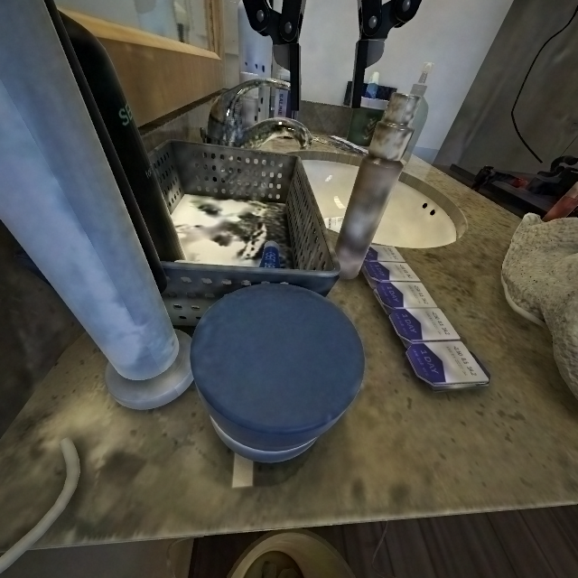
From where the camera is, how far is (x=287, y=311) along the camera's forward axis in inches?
4.14

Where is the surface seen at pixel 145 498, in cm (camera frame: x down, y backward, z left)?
(8.4, -9.3, 5.7)

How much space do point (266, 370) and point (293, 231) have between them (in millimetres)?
178

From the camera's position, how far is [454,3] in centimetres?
58.6

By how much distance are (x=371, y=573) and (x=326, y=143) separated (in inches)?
47.30

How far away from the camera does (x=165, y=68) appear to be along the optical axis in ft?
0.83

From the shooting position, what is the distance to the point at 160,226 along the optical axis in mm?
141

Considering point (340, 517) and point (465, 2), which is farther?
point (465, 2)

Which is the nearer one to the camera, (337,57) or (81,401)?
(81,401)

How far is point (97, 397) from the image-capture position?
0.385 feet

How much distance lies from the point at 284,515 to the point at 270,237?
0.21m

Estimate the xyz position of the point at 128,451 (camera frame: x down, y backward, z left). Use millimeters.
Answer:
(72, -104, 71)

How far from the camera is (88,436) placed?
0.346 ft

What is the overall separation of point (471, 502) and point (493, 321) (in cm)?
14.5

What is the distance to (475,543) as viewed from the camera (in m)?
0.72

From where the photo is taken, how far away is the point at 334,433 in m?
0.12

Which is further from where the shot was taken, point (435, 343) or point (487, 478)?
point (435, 343)
